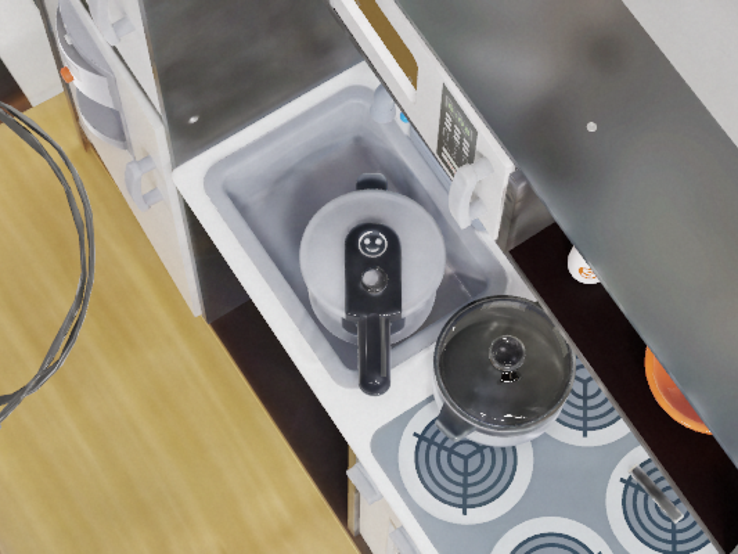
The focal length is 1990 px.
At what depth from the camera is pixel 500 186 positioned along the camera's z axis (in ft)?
4.860

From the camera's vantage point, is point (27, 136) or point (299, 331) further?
point (299, 331)

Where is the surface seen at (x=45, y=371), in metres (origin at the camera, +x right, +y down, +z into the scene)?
(-0.185, 0.054, 1.138)

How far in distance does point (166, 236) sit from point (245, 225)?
0.304 metres

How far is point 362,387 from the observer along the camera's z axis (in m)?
1.726

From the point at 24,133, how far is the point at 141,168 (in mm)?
672

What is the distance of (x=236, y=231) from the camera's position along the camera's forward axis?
1802mm

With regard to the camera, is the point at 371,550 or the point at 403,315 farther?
the point at 371,550

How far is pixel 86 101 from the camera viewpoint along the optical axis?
1.991 metres

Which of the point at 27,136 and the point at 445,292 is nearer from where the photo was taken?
the point at 27,136

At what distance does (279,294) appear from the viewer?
5.846 ft

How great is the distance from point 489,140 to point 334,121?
433 mm

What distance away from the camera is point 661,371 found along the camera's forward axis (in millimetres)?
1527

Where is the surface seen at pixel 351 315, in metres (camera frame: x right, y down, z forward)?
(-0.016, 0.033, 1.745)

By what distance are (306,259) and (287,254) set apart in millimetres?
101

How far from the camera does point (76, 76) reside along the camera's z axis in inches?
73.90

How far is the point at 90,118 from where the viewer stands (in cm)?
198.4
